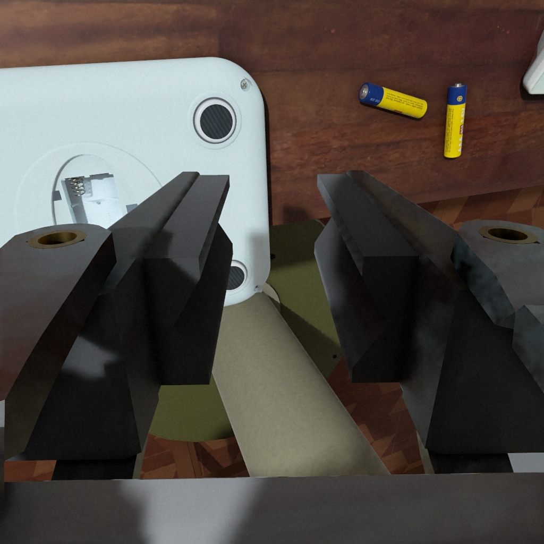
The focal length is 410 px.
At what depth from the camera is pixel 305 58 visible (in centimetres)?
21.2

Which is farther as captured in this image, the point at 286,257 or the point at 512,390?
the point at 286,257

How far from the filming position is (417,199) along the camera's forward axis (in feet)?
0.931

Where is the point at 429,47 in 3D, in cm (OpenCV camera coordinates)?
(9.0, -12.8, 23.4)

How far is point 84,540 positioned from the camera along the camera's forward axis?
0.021 meters

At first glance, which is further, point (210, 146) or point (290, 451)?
point (290, 451)

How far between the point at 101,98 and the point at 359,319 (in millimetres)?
160

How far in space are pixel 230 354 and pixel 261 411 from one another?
126 millimetres

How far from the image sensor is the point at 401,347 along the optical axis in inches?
2.43

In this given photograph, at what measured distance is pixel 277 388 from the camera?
21.64 inches

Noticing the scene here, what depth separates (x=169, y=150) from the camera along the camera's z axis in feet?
0.637

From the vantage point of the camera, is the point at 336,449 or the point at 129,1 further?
the point at 336,449

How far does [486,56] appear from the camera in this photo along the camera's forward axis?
0.823 ft

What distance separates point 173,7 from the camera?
18.1cm

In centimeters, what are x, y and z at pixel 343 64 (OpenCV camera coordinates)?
(3.8, -11.2, 22.1)

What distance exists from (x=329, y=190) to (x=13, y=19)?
0.161 metres

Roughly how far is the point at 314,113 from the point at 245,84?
0.048 metres
